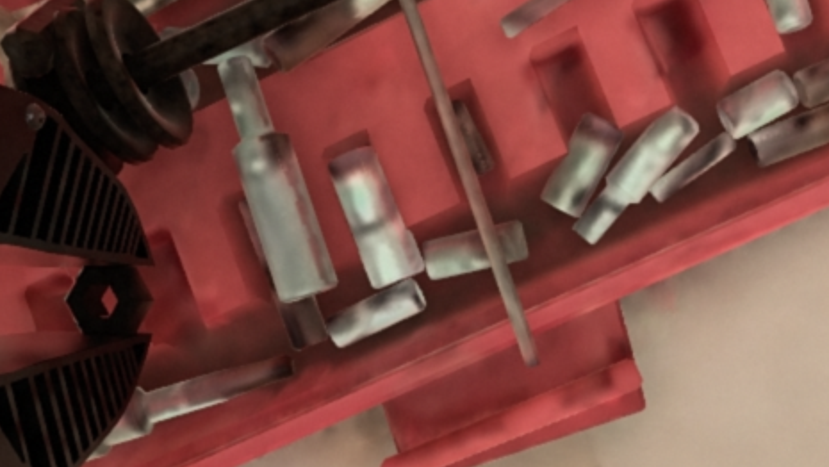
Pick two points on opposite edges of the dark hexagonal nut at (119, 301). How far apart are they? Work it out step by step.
Actual span: about 1.6 cm
Edge pixels: (64, 301), (155, 301)
Apparent span = 155 - 64 = 91 px
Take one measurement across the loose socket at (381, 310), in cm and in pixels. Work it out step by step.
Actual span: about 2.1 cm
Edge pixels: (330, 335), (420, 292)
Apparent span = sqrt((420 - 330)^2 + (335 - 292)^2) = 100 px
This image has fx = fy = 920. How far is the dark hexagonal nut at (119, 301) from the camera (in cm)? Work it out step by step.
Distance from the camera = focal length * actual span / apparent span = 920 * 1.6 / 91 = 16.2 cm
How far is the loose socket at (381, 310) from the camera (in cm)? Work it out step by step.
Distance from the camera = focal length * actual span / apparent span = 920 * 2.1 / 100 = 19.3 cm
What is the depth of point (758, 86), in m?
0.18
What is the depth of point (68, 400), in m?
0.15
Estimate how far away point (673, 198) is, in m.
0.19
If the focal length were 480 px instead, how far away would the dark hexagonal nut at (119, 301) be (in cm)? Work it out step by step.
Distance from the camera = focal length * actual span / apparent span = 480 * 1.6 / 91 = 8.4 cm
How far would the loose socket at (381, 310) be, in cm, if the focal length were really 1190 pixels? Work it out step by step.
Distance from the camera = focal length * actual span / apparent span = 1190 * 2.1 / 100 = 25.0 cm
